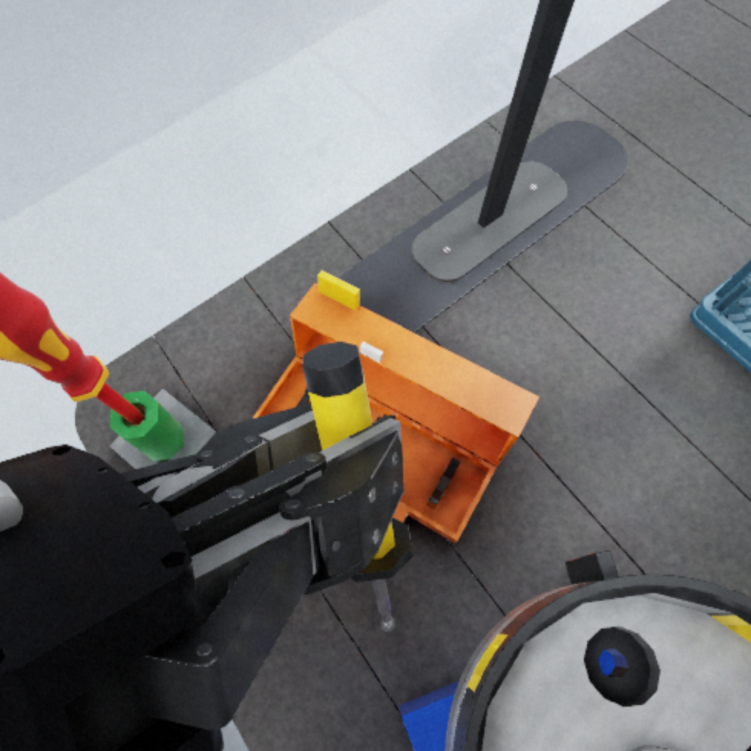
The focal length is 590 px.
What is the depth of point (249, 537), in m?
0.15
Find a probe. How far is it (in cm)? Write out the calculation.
Location: (342, 370)
Edges: (311, 400), (365, 386)
Span in pixels = √((365 − 311)² + (400 − 386)²) = 56 px
Real span ≈ 1.8 cm
Depth = focal length × real span ÷ span in pixels = 590 × 1.8 ÷ 56 = 19.0 cm
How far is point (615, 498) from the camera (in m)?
0.38
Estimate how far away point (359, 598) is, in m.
0.37
